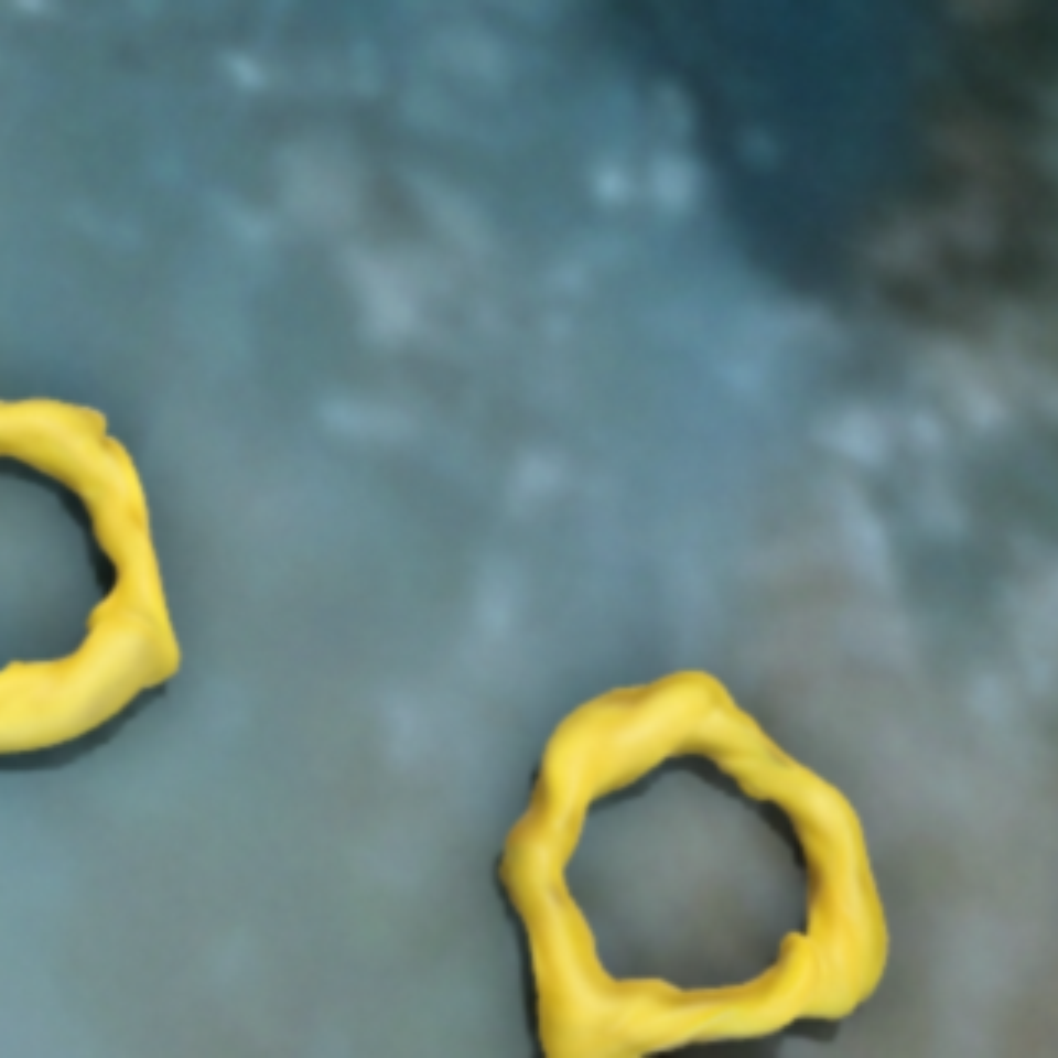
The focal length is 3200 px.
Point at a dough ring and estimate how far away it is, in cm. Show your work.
Pixel: (530, 877)
Endpoints: (641, 688), (727, 1038)
Size in the image = √((727 - 641)² + (1038 - 688)²) = 360 px
Physical size ≈ 5.3 cm
Distance from the camera = focal length × physical size / size in the image = 3200 × 5.3 / 360 = 47.1 cm
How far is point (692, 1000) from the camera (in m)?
0.442
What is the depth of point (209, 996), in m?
0.434
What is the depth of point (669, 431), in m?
0.504
